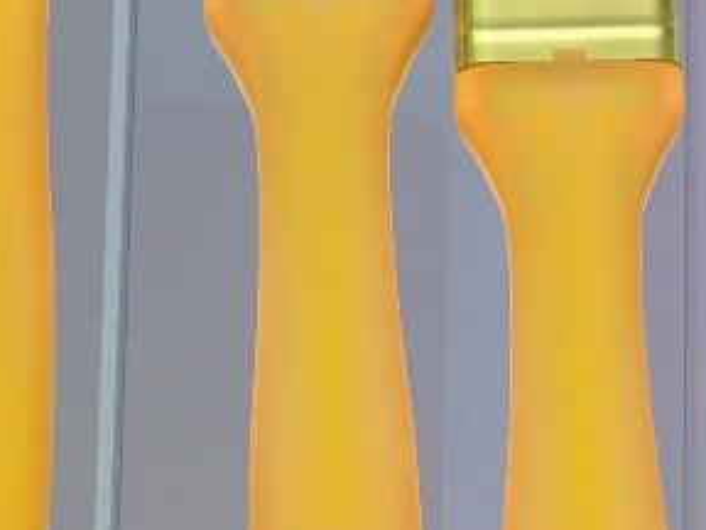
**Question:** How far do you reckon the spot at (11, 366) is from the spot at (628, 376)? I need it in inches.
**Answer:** 2.2 in.

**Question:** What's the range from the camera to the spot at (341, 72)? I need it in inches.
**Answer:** 27.4 in.

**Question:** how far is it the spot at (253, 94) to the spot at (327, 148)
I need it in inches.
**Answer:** 0.4 in.

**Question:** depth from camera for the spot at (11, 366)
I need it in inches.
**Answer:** 27.0 in.

